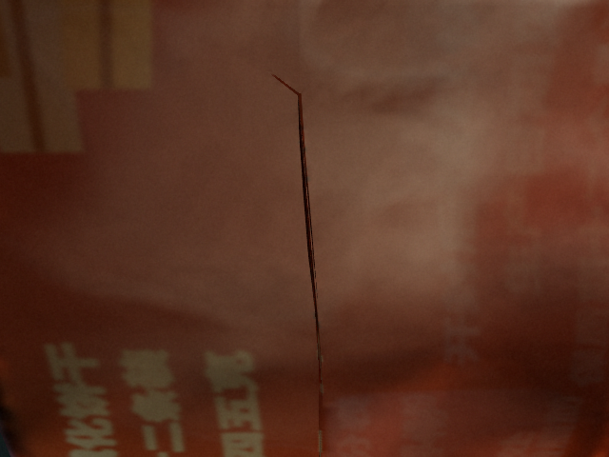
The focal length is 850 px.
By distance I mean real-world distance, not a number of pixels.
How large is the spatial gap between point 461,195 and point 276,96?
2.3 centimetres

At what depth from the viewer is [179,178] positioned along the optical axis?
0.092 metres

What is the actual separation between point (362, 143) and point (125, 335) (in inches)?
1.49

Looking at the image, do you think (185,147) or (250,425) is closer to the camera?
(185,147)

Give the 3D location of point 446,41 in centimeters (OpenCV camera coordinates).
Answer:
(1.4, -1.8, 8.4)

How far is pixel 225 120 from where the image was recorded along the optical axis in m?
0.088

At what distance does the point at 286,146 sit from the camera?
9.0 centimetres

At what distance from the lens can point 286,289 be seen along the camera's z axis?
0.100m

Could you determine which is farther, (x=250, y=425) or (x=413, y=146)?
(x=250, y=425)

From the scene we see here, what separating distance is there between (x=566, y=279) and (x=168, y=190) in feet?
0.154

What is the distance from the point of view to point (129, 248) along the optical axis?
96 mm

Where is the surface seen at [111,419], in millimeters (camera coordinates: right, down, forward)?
(-25, 25, 111)

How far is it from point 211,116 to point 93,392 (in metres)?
0.042

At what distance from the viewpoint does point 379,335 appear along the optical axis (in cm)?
10.4

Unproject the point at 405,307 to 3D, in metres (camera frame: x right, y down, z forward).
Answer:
(0.012, 0.009, 0.102)

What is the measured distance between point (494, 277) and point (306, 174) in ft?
0.085

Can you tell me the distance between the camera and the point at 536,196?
0.094 m

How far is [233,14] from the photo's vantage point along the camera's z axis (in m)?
0.081

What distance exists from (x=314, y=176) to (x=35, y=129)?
3.0 cm

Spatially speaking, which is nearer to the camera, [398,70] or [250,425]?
[398,70]

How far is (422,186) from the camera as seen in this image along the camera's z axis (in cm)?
9.3
